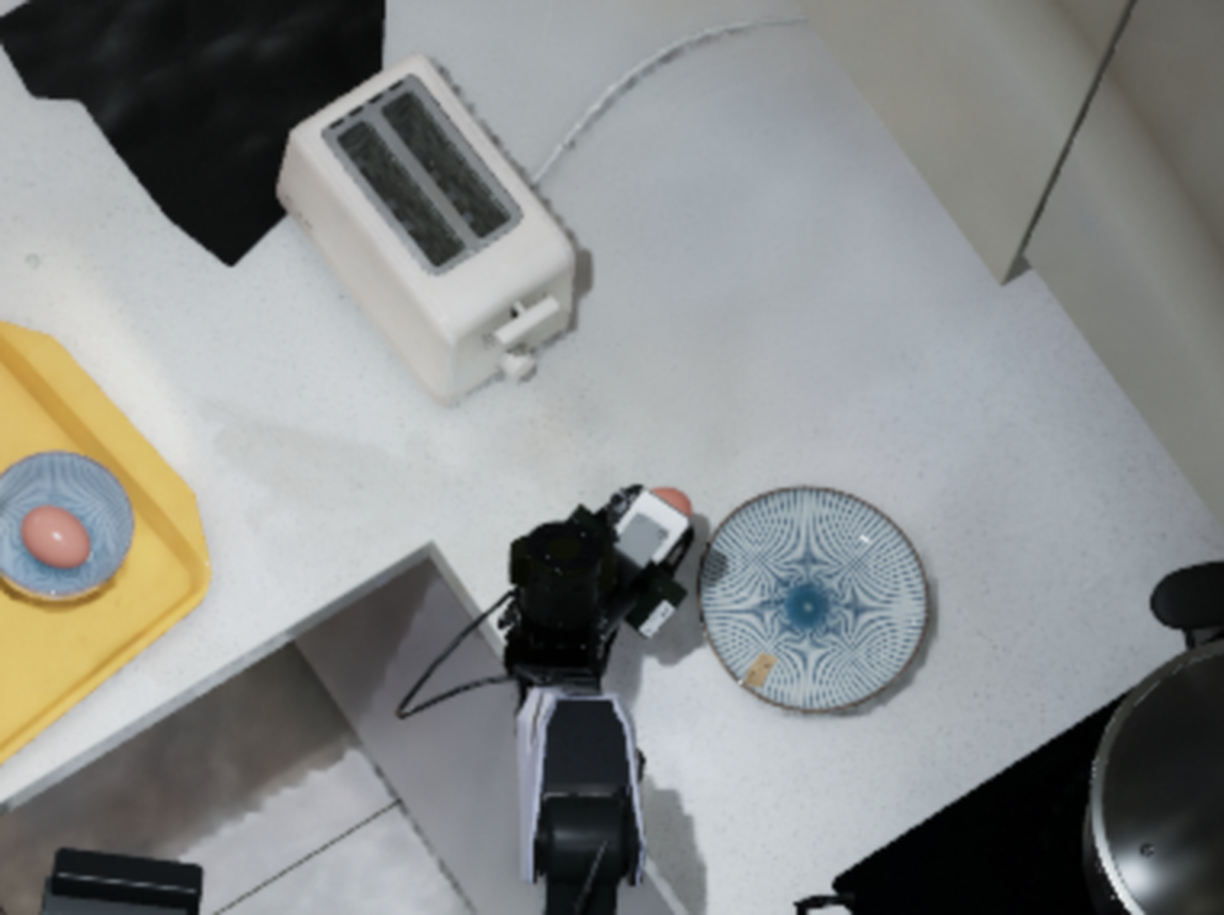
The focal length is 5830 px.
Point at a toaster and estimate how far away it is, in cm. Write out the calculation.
Pixel: (422, 178)
Edges: (334, 102), (533, 363)
Apparent size = √((533 - 334)² + (363 - 102)²) = 328 px
True size ≈ 25.6 cm
Depth = focal length · true size / apparent size = 5830 · 25.6 / 328 = 455.0 cm
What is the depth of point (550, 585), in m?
4.193
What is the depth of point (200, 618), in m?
4.446
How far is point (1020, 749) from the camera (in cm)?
448.1
